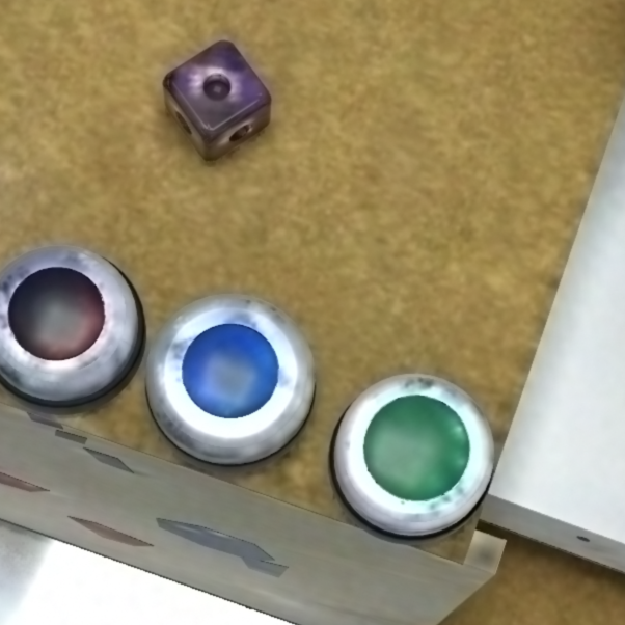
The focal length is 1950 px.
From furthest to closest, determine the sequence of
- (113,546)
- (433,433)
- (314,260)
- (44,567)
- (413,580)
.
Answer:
(44,567), (113,546), (413,580), (314,260), (433,433)

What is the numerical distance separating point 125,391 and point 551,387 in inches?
9.25

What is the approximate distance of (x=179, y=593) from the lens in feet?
4.068

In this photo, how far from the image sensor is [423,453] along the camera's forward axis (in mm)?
795

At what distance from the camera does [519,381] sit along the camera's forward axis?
33.28 inches

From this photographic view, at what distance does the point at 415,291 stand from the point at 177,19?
164 millimetres

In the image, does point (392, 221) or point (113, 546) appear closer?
point (392, 221)

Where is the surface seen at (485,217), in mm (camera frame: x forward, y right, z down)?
(864, 76, -42)

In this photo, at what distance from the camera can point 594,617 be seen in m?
1.059

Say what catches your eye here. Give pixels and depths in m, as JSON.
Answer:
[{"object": "blue button", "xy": [226, 453], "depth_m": 0.797}, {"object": "purple cube", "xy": [223, 106], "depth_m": 0.835}, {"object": "dark red button", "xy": [58, 308], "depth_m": 0.805}, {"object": "green button", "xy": [432, 455], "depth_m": 0.795}]

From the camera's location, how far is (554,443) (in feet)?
3.134

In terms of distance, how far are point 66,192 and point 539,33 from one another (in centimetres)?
22.4

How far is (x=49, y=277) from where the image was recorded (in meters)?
0.809

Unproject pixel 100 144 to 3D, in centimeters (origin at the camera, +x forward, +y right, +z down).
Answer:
(86.5, -9.3, -7.4)

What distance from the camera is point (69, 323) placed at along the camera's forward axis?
2.636ft

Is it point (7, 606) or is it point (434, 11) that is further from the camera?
point (7, 606)

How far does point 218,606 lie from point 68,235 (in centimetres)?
44.6

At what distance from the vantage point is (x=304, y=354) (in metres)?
0.807
